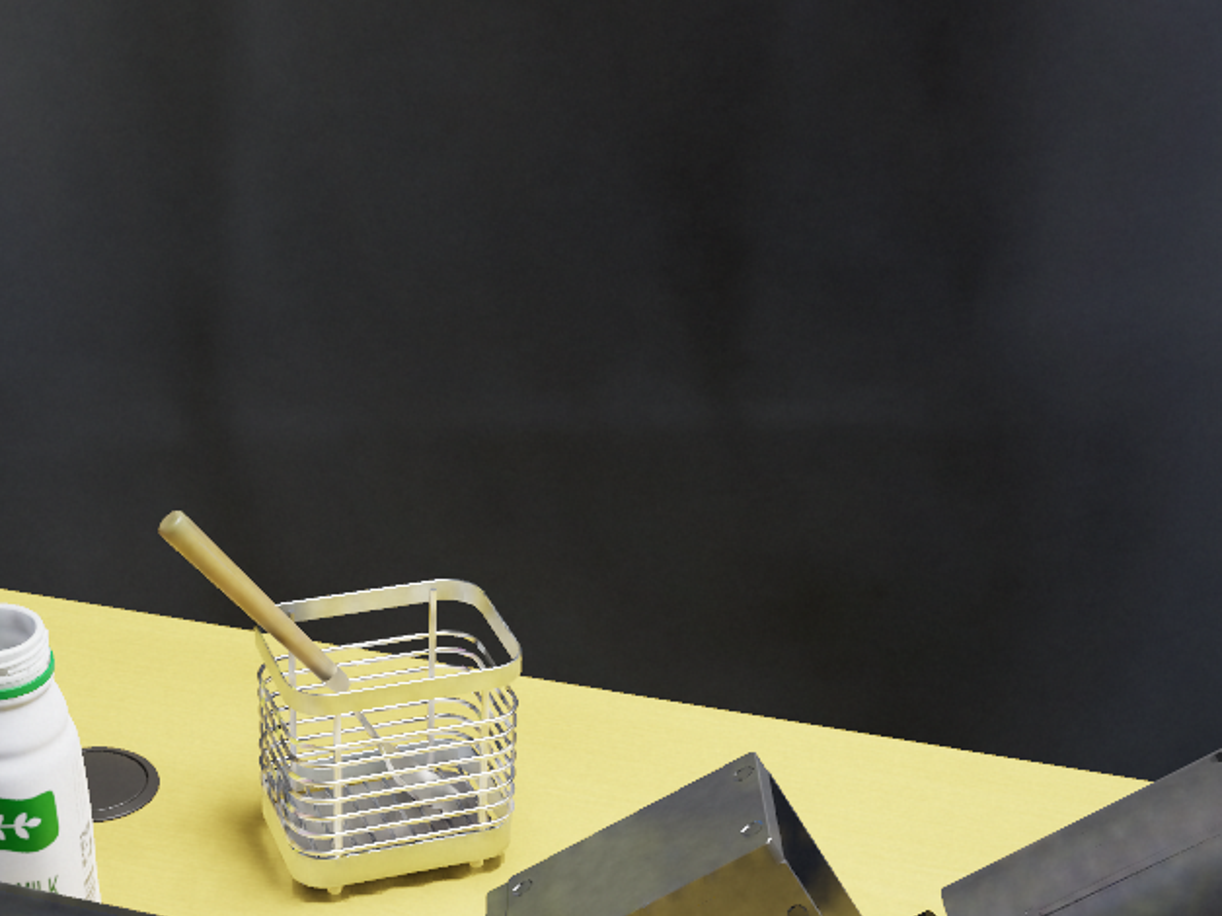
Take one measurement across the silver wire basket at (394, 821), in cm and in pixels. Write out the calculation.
Real span ≈ 10.9 cm
Edges: (259, 741), (516, 731)
Apparent span = √((516 - 259)² + (741 - 731)²) = 257 px
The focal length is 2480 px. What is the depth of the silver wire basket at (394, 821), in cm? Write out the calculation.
Depth = focal length × real span / apparent span = 2480 × 10.9 / 257 = 105.2 cm
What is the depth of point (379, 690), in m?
0.982
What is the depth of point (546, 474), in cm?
162.3
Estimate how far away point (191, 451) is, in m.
1.628
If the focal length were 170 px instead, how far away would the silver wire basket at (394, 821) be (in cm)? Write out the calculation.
Depth = focal length × real span / apparent span = 170 × 10.9 / 257 = 7.2 cm
